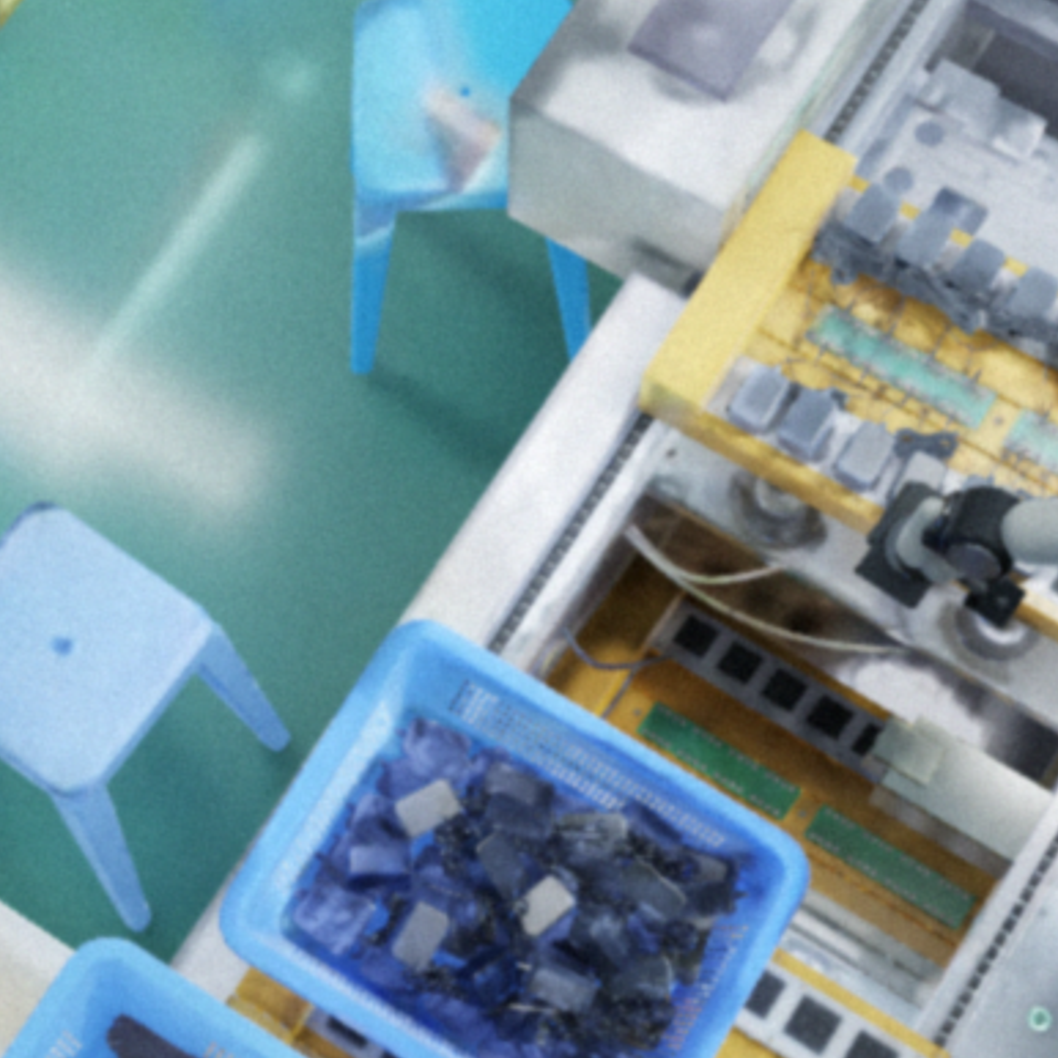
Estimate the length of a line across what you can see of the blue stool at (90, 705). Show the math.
Real size: about 25.1 cm
Edge pixels: (33, 780), (178, 592)
Size in the image = sqrt((178 - 33)^2 + (780 - 592)^2) = 237 px
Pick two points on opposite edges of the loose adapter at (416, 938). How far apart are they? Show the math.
Real size: about 6.4 cm
Edge pixels: (397, 968), (438, 907)
Size in the image = sqrt((438 - 397)^2 + (968 - 907)^2) = 73 px
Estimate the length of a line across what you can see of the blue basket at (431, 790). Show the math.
Real size: about 42.0 cm
Edge pixels: (304, 769), (728, 1030)
Size in the image = sqrt((728 - 304)^2 + (1030 - 769)^2) = 498 px
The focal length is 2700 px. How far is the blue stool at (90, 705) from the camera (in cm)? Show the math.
Distance = focal length * real size / size in the image = 2700 * 25.1 / 237 = 285.9 cm
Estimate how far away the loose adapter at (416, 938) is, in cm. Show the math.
Distance = focal length * real size / size in the image = 2700 * 6.4 / 73 = 236.7 cm
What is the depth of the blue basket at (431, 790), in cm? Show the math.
Distance = focal length * real size / size in the image = 2700 * 42.0 / 498 = 227.7 cm
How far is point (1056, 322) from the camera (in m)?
2.590
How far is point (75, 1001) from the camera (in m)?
2.035
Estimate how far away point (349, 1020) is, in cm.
227.2
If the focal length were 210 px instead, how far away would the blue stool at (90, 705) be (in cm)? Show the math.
Distance = focal length * real size / size in the image = 210 * 25.1 / 237 = 22.2 cm
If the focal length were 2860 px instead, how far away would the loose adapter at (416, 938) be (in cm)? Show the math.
Distance = focal length * real size / size in the image = 2860 * 6.4 / 73 = 250.7 cm
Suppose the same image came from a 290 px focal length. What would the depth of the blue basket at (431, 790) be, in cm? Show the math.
Distance = focal length * real size / size in the image = 290 * 42.0 / 498 = 24.5 cm
